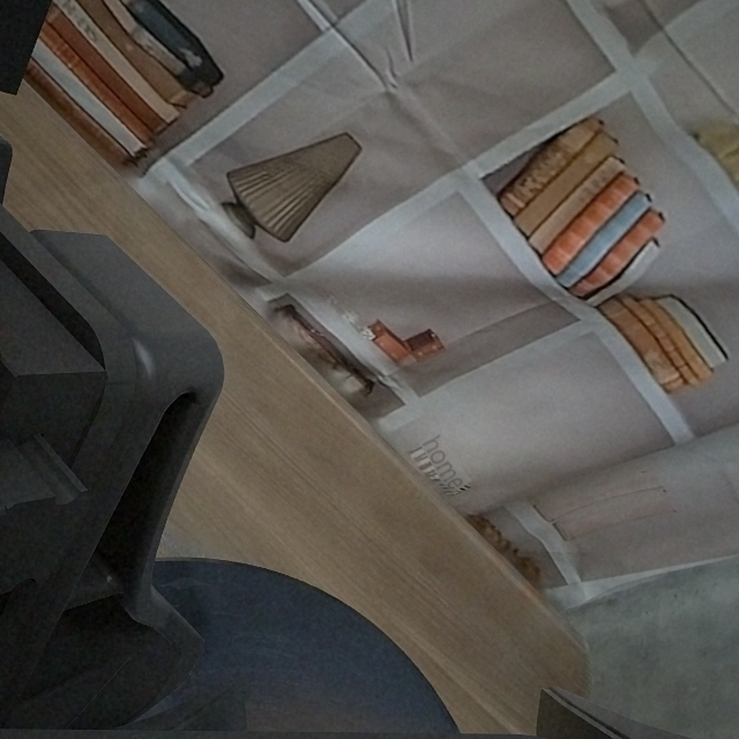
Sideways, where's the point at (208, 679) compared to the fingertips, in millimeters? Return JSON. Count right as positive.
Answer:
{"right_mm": -43}
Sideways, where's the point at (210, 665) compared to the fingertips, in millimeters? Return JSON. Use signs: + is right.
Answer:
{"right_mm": -40}
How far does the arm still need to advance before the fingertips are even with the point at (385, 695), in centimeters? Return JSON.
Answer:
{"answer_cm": 1.0}
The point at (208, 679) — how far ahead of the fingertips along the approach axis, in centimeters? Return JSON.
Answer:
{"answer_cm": 3.9}
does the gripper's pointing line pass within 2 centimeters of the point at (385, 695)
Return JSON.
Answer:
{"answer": true}
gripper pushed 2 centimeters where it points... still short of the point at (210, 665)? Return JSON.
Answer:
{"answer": true}
